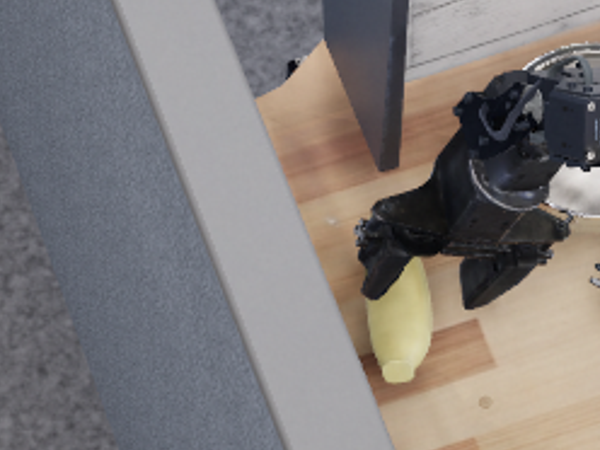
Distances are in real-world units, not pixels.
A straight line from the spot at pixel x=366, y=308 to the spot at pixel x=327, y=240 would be 4 cm long.
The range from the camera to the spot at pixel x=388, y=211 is 182 cm.
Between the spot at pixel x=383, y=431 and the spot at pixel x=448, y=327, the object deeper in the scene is the spot at pixel x=448, y=327.
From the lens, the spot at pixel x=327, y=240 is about 193 cm away.
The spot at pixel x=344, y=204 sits 194 cm from the camera.
